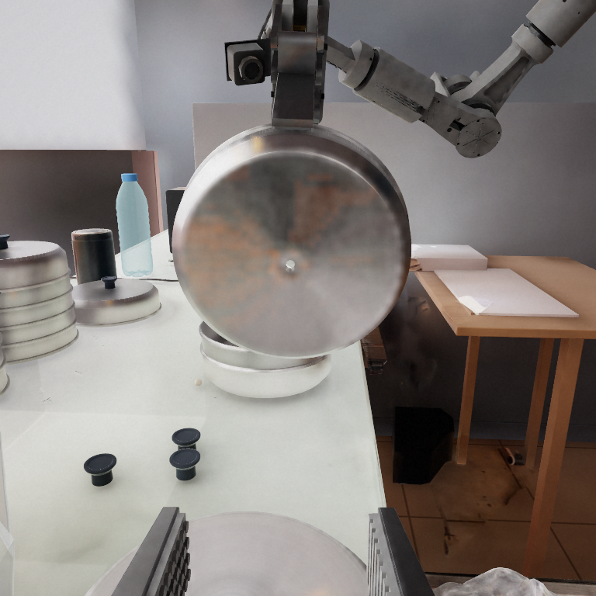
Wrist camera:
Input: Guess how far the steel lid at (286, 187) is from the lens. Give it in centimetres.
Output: 28.2 cm.
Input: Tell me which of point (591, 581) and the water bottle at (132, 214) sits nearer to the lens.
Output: Point (591, 581).
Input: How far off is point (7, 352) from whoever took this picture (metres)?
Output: 0.607 m.
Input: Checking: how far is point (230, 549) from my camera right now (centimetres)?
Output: 25.0 cm.
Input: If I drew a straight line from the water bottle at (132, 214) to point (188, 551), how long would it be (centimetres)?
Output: 83.9 cm.
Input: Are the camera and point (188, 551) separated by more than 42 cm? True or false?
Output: False.
